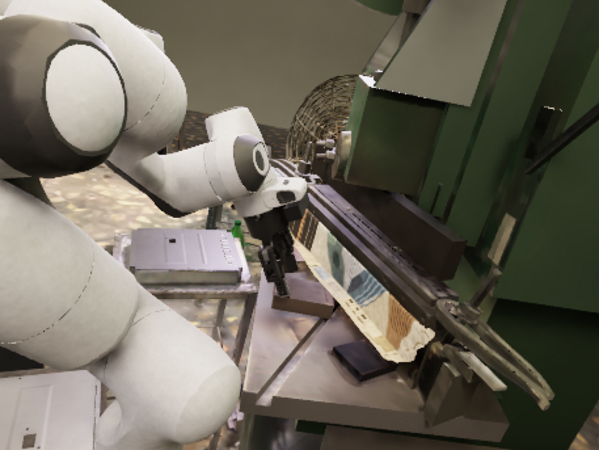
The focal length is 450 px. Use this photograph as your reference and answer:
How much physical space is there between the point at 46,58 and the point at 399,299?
638 millimetres

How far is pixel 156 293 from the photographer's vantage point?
1208 millimetres

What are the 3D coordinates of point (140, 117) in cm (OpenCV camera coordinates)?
(-15.2, -10.3, 43.4)

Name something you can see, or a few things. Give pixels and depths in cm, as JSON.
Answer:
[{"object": "silver metal panel", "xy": [194, 245], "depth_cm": 135.2}, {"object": "brown block", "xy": [306, 295], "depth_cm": 88.1}]

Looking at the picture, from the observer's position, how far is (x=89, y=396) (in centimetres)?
90.6

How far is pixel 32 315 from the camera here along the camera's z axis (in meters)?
0.336

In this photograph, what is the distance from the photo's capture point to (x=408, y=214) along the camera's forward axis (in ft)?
2.527

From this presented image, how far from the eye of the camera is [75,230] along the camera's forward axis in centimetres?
37.3

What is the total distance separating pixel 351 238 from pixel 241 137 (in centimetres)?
33.8

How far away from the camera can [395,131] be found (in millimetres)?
752

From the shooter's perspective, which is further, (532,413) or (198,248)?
(198,248)

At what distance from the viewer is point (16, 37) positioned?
25.9 cm

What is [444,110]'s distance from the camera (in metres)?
0.733

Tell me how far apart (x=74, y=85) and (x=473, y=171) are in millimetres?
628

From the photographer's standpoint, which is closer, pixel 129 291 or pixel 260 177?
pixel 129 291

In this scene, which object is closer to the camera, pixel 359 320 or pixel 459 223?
pixel 459 223

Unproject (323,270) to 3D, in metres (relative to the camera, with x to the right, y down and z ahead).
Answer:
(0.050, 0.097, 0.966)

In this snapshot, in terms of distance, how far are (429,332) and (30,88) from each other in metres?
0.622
